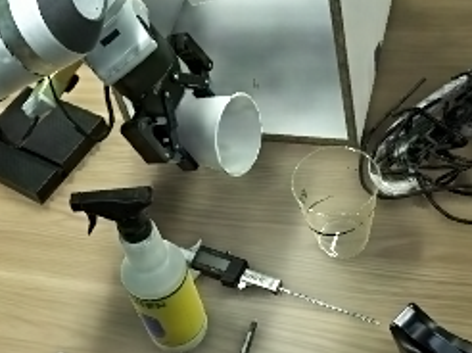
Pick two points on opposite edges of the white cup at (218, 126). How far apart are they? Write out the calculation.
Real size ≈ 8.2 cm
Edge pixels: (215, 95), (224, 170)
Apparent size = √((224 − 215)² + (170 − 95)²) = 76 px
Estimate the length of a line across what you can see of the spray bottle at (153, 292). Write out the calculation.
Real size ≈ 6.6 cm
Edge pixels: (132, 301), (191, 277)
Apparent size = √((191 − 132)² + (301 − 277)²) = 64 px
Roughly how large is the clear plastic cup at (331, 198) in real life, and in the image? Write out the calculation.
Real size ≈ 12.1 cm
Edge pixels: (320, 249), (344, 146)
Apparent size = √((344 − 320)² + (249 − 146)²) = 106 px
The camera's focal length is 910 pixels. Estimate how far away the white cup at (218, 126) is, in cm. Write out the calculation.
Distance = focal length × real size / apparent size = 910 × 8.2 / 76 = 98.2 cm
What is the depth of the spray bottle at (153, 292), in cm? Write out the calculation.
Distance = focal length × real size / apparent size = 910 × 6.6 / 64 = 93.8 cm
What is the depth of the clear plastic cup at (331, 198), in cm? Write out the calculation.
Distance = focal length × real size / apparent size = 910 × 12.1 / 106 = 103.9 cm
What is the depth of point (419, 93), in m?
1.161
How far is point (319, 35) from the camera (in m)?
1.253
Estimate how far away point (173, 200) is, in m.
1.154
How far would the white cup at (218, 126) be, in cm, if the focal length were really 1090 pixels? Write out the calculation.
Distance = focal length × real size / apparent size = 1090 × 8.2 / 76 = 117.6 cm
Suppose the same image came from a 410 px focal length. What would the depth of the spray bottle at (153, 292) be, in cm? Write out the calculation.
Distance = focal length × real size / apparent size = 410 × 6.6 / 64 = 42.3 cm
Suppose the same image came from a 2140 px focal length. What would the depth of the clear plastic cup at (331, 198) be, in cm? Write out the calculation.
Distance = focal length × real size / apparent size = 2140 × 12.1 / 106 = 244.3 cm
